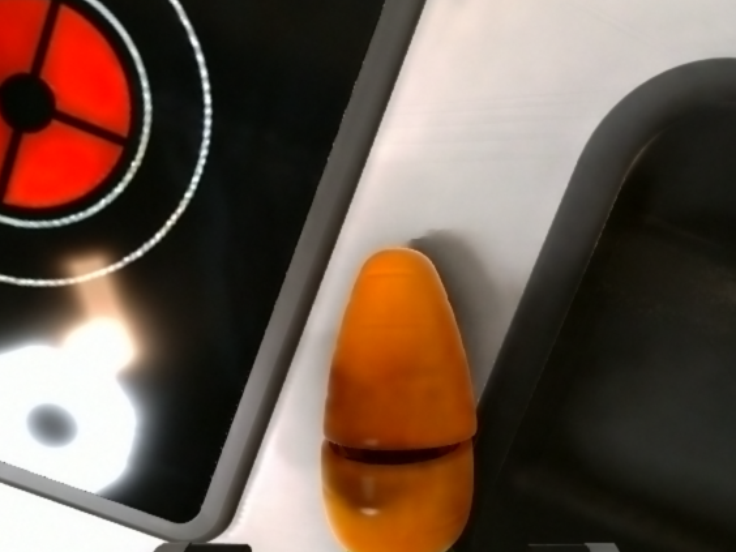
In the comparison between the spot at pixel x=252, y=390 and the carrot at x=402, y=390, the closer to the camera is the carrot at x=402, y=390.
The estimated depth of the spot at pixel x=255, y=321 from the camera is 13.9cm.
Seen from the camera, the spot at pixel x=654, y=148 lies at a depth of 14.7cm.
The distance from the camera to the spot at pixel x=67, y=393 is 14.5cm.
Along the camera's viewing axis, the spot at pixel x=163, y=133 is 13.8cm out.
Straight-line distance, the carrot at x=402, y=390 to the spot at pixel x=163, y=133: 8.9cm.
